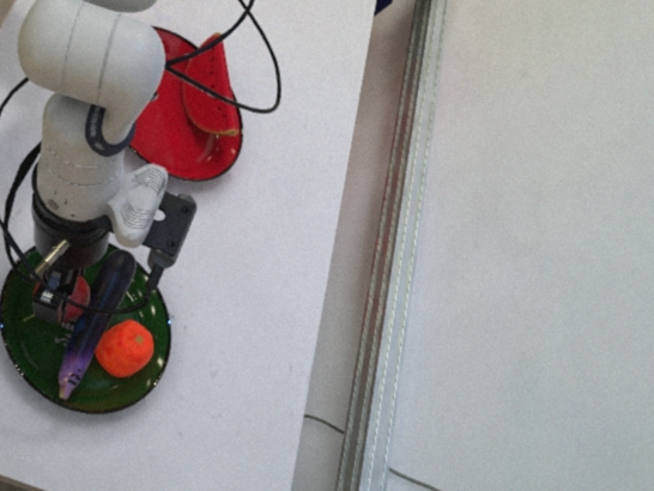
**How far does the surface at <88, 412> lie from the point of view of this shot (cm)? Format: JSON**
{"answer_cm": 88}

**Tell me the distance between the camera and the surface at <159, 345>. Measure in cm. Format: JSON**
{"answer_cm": 100}

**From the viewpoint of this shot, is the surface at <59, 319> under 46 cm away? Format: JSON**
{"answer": false}

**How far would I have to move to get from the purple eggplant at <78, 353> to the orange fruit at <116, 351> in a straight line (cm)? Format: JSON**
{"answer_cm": 5}

